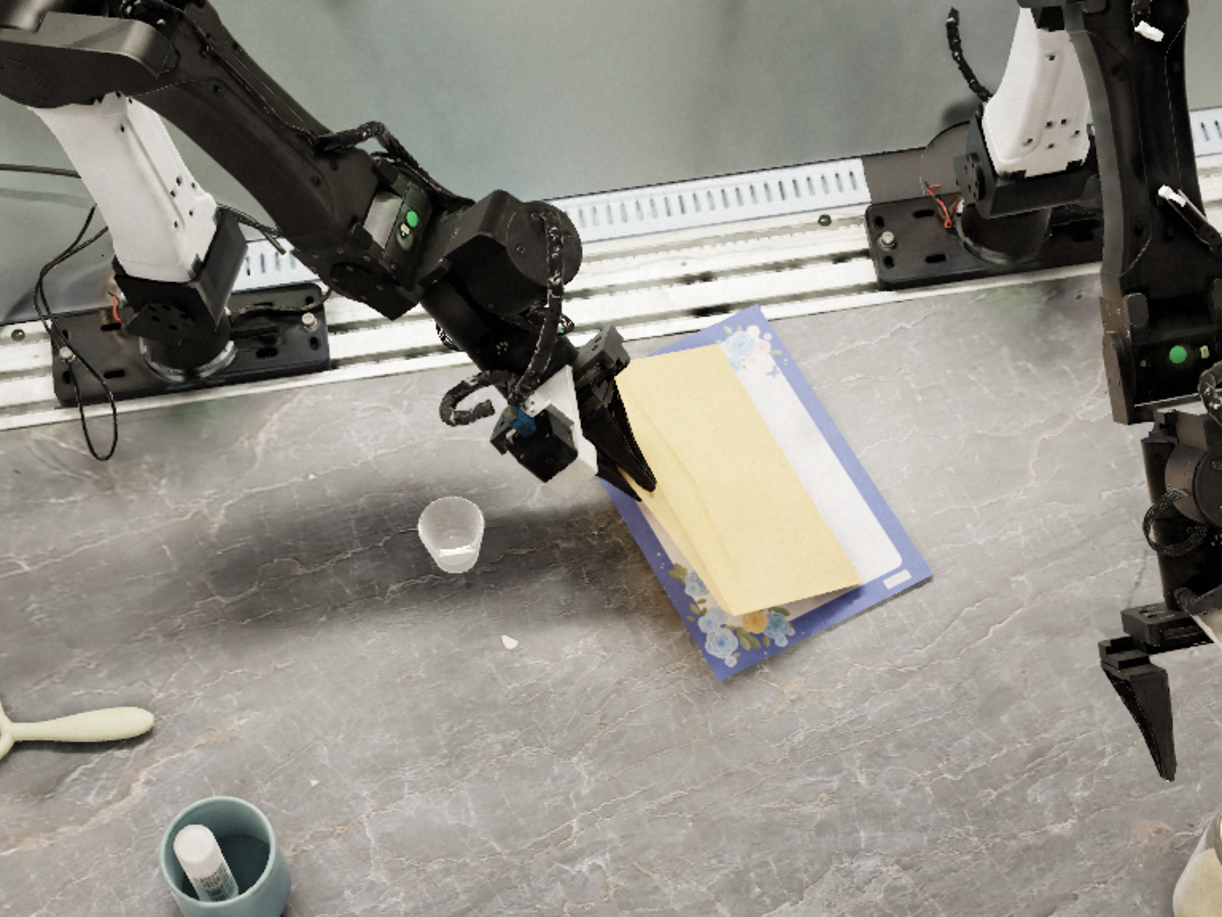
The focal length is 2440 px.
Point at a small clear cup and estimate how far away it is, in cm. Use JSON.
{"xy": [455, 527], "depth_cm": 172.0}
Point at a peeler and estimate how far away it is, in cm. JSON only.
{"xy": [99, 725], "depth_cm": 165.5}
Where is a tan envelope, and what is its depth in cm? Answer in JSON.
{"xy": [680, 432], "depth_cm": 172.8}
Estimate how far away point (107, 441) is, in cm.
177.5
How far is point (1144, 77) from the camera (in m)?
1.414
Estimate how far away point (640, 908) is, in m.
1.598
